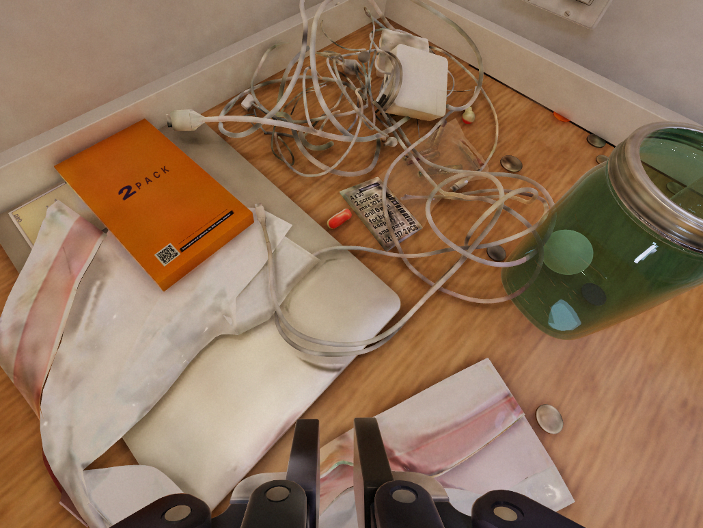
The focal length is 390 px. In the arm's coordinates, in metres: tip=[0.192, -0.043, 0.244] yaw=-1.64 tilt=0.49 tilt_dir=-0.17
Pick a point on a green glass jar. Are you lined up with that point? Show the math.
Green glass jar: at (647, 247)
Going straight down, the gripper lands at: (318, 462)
Error right in the picture ≈ 0.184 m
Error up in the picture ≈ 0.101 m
Picture right, in the arm's axes = (cos(yaw), sin(yaw)) = (cos(-1.64), sin(-1.64)) = (-0.069, -0.998)
Picture up, in the arm's axes = (-sin(yaw), cos(yaw)) = (0.998, -0.069)
Move = error right · picture right + error up · picture up = 0.184 · (-0.069, -0.998) + 0.101 · (0.998, -0.069) = (0.088, -0.191) m
Goal = tip + move = (0.192, -0.043) + (0.088, -0.191) = (0.280, -0.234) m
Length of the move = √(0.088² + (-0.191)²) = 0.210 m
Lined up (within 0.02 m)? 0.210 ≥ 0.02, so no
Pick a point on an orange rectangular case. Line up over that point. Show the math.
Orange rectangular case: at (148, 173)
Going straight down, the gripper lands at: (318, 462)
Error right in the picture ≈ -0.159 m
Error up in the picture ≈ 0.226 m
Picture right, in the arm's axes = (cos(yaw), sin(yaw)) = (cos(-1.64), sin(-1.64)) = (-0.069, -0.998)
Picture up, in the arm's axes = (-sin(yaw), cos(yaw)) = (0.998, -0.069)
Move = error right · picture right + error up · picture up = -0.159 · (-0.069, -0.998) + 0.226 · (0.998, -0.069) = (0.237, 0.143) m
Goal = tip + move = (0.192, -0.043) + (0.237, 0.143) = (0.429, 0.100) m
Length of the move = √(0.237² + 0.143²) = 0.277 m
Lined up before moving (within 0.02 m)? 0.277 ≥ 0.02, so no
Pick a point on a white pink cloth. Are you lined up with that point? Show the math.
White pink cloth: at (95, 380)
Going straight down, the gripper lands at: (318, 462)
Error right in the picture ≈ -0.157 m
Error up in the picture ≈ 0.048 m
Picture right, in the arm's axes = (cos(yaw), sin(yaw)) = (cos(-1.64), sin(-1.64)) = (-0.069, -0.998)
Picture up, in the arm's axes = (-sin(yaw), cos(yaw)) = (0.998, -0.069)
Move = error right · picture right + error up · picture up = -0.157 · (-0.069, -0.998) + 0.048 · (0.998, -0.069) = (0.059, 0.153) m
Goal = tip + move = (0.192, -0.043) + (0.059, 0.153) = (0.251, 0.110) m
Length of the move = √(0.059² + 0.153²) = 0.164 m
Lined up (within 0.02 m)? 0.164 ≥ 0.02, so no
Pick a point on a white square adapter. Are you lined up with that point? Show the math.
White square adapter: at (425, 97)
Going straight down, the gripper lands at: (318, 462)
Error right in the picture ≈ 0.118 m
Error up in the picture ≈ 0.346 m
Picture right, in the arm's axes = (cos(yaw), sin(yaw)) = (cos(-1.64), sin(-1.64)) = (-0.069, -0.998)
Picture up, in the arm's axes = (-sin(yaw), cos(yaw)) = (0.998, -0.069)
Move = error right · picture right + error up · picture up = 0.118 · (-0.069, -0.998) + 0.346 · (0.998, -0.069) = (0.337, -0.142) m
Goal = tip + move = (0.192, -0.043) + (0.337, -0.142) = (0.529, -0.185) m
Length of the move = √(0.337² + (-0.142)²) = 0.366 m
Lined up (within 0.02 m)? 0.366 ≥ 0.02, so no
